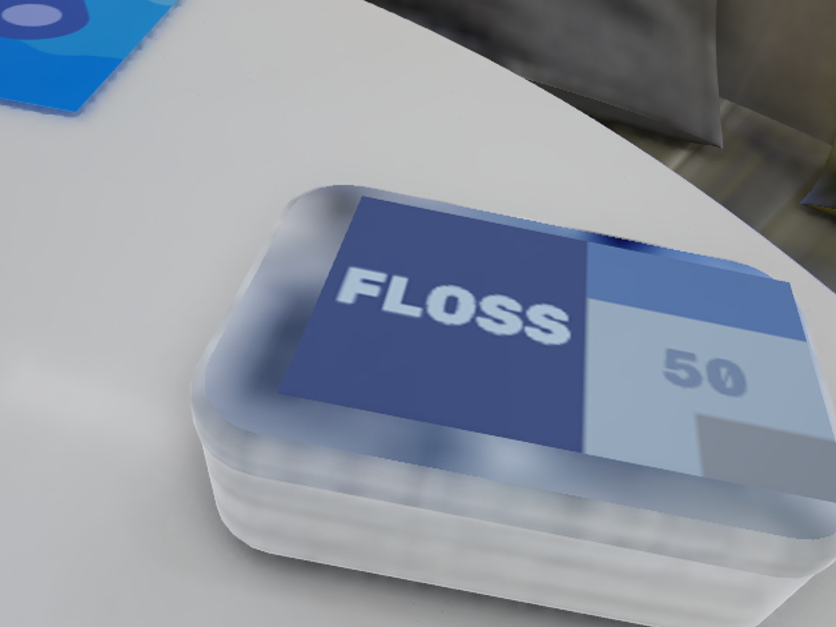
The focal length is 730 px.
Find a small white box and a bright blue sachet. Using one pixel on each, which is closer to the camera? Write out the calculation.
Small white box: pixel (716, 478), depth: about 9.6 cm
Bright blue sachet: pixel (71, 31), depth: about 21.1 cm
Comparison: 9.6 < 21.1
Closer: small white box
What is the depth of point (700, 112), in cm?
65.6
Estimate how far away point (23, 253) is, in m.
0.15
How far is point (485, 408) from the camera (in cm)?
9.8
